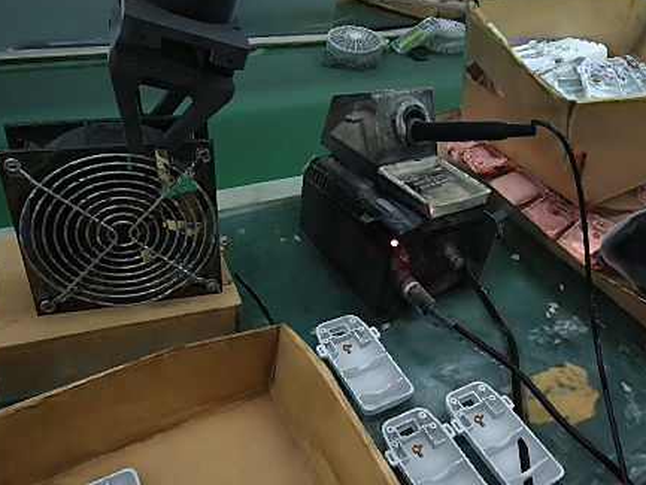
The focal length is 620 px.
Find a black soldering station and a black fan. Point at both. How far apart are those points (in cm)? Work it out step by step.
Black soldering station: pixel (340, 224), depth ≈ 53.9 cm
Black fan: pixel (58, 206), depth ≈ 39.3 cm
Difference across the image ≈ 16.9 cm
Depth difference = 53.9 − 39.3 = 14.6 cm
Total distance = √(difference across the image² + depth difference²) = √(16.9² + 14.6²) = 22.3 cm
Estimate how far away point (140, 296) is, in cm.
43.4
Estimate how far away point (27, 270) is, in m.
0.391
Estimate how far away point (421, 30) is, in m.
1.072
